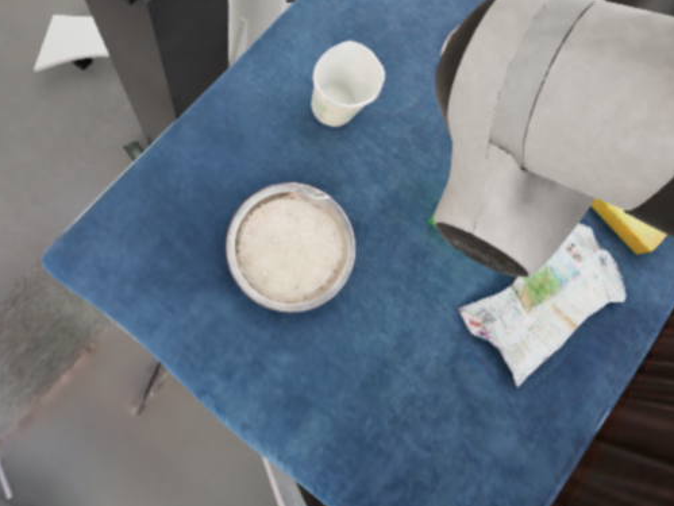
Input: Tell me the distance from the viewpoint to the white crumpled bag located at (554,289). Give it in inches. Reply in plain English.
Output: In this image, the depth of the white crumpled bag located at (554,289) is roughly 25.9 inches.
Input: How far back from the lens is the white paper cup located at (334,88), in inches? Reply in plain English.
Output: The range from the camera to the white paper cup located at (334,88) is 26.1 inches.
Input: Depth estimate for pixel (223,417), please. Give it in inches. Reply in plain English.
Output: The camera is separated from pixel (223,417) by 23.6 inches.
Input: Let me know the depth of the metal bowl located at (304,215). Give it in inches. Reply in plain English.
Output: Relative to the camera, the metal bowl located at (304,215) sits at a depth of 24.2 inches.
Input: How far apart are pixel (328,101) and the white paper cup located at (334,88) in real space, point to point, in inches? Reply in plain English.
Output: Pixel (328,101) and the white paper cup located at (334,88) sit about 3.6 inches from each other.
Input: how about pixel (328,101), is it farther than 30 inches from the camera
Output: no
